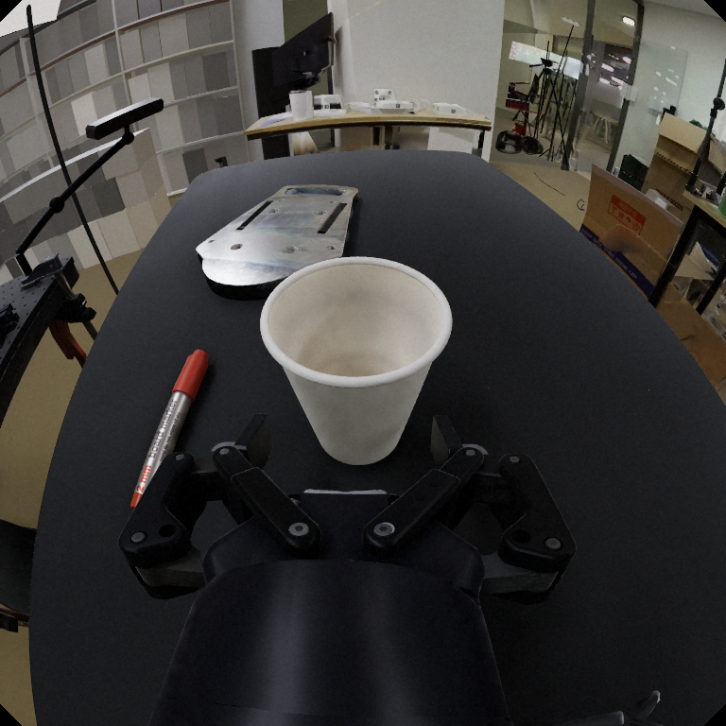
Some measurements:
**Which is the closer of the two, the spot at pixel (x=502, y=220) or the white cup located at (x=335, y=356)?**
The white cup located at (x=335, y=356).

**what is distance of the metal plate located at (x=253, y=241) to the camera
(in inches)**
14.8 inches.

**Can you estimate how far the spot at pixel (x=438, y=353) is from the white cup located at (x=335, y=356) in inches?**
4.0 inches.

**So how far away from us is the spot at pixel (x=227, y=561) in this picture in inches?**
3.2 inches.

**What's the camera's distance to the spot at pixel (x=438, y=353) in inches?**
5.4 inches.

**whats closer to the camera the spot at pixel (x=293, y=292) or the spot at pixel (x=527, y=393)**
The spot at pixel (x=293, y=292).

